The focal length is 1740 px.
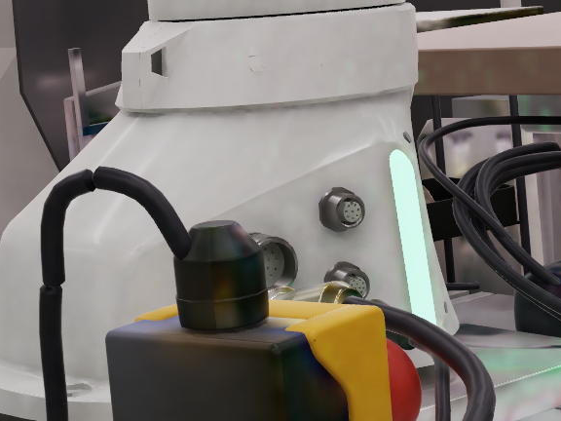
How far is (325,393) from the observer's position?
1.693 feet

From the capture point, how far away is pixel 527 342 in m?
0.75

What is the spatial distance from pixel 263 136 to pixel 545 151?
8.88 inches

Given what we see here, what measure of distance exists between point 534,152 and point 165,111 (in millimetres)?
233

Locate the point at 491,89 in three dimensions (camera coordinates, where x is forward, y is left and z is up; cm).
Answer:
(91.0, -11.0, 6.3)

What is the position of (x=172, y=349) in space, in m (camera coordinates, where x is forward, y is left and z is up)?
(0.522, 0.032, -0.041)

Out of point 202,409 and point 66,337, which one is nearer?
point 202,409

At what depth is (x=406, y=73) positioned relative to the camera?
2.372 ft

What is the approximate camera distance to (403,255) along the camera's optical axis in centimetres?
71.0

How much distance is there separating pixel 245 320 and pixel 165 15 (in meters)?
0.23

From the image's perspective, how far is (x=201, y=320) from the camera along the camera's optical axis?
1.706ft

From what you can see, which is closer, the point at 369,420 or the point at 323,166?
the point at 369,420

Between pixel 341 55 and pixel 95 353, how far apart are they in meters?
0.15

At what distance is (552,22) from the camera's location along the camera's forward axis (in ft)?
3.46

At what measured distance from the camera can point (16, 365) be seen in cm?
68.9

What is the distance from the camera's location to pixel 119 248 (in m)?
0.66

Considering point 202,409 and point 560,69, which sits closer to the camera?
point 202,409
